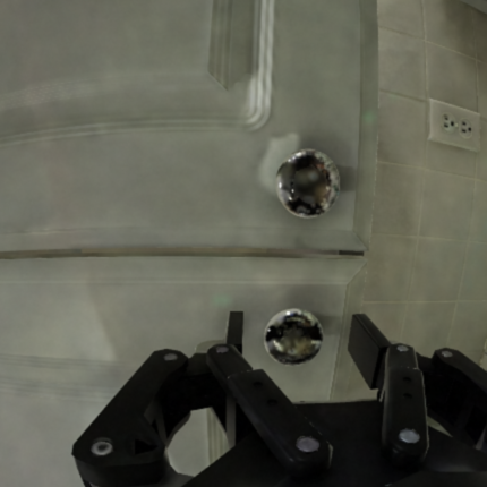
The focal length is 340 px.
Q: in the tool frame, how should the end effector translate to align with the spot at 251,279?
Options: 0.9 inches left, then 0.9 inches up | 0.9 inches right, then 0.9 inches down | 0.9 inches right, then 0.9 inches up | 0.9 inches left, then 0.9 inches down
0.9 inches left, then 0.9 inches up
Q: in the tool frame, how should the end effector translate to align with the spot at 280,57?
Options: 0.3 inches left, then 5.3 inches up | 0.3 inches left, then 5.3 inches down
0.3 inches left, then 5.3 inches up
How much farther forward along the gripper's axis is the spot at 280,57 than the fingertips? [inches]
0.5 inches
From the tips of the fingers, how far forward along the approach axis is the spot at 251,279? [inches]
0.4 inches
